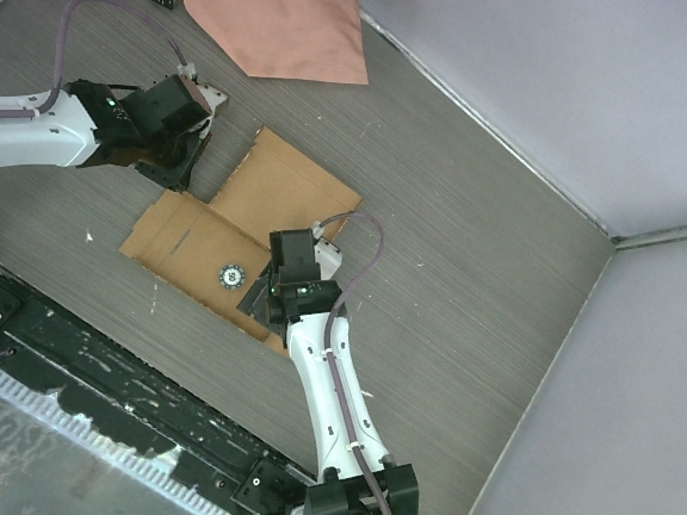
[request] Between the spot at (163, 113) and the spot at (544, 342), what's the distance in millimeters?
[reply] 770 mm
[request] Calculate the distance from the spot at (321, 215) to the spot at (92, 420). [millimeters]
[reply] 451 mm
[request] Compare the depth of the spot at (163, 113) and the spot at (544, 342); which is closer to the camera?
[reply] The spot at (163, 113)
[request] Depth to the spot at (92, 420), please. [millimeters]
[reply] 754 mm
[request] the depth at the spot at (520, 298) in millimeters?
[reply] 952 mm
